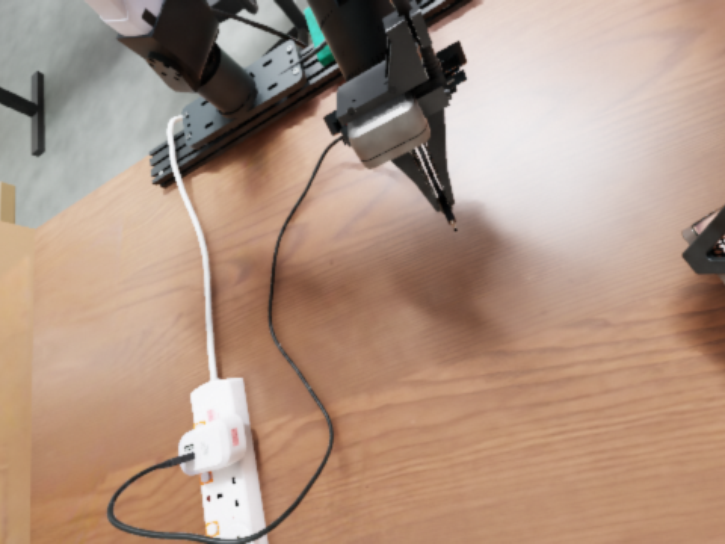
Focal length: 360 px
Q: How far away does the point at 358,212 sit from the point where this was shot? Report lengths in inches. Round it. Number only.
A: 17
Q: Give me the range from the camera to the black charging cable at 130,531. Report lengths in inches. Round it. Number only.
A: 12
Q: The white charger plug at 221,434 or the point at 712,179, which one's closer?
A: point at 712,179
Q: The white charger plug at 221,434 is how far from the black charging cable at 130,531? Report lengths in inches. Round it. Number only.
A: 4
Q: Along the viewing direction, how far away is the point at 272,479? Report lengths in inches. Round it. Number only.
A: 17
